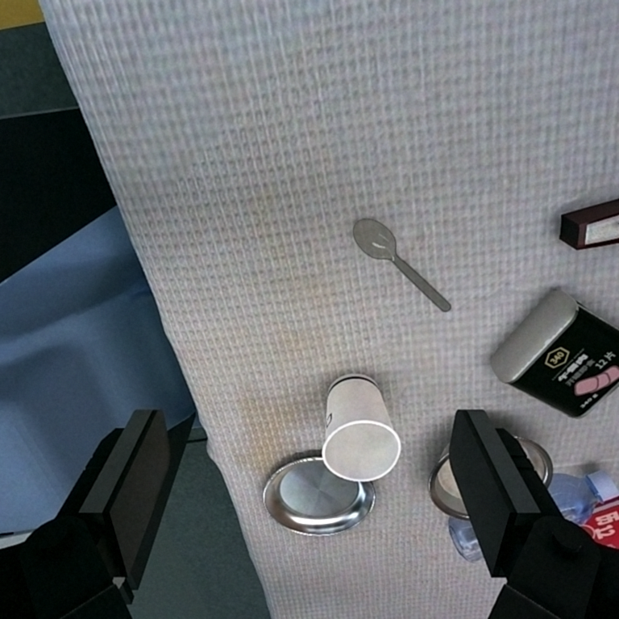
which one is more distant the black tin can seen at <553, 303> or the point at <89, 212>
Answer:
the point at <89, 212>
Pick the nearer of the plate seen at <294, 493> and the dark red bar seen at <602, 230>.
Answer:
the dark red bar
how far the black tin can seen at <553, 303> from the white paper cup seen at <351, 413>
Use centimetres.
Answer:
~21.7 centimeters
Depth to the white paper cup seen at <351, 413>, please. Use centimetres.
Answer:
~41.2 centimeters
The spoon seen at <379, 236> is how far from the camera (centimetres)?
Answer:
~40.3 centimeters
In terms of distance to the camera, which is greater: the point at <122, 612> or the point at <59, 524>?
Answer:
the point at <59, 524>
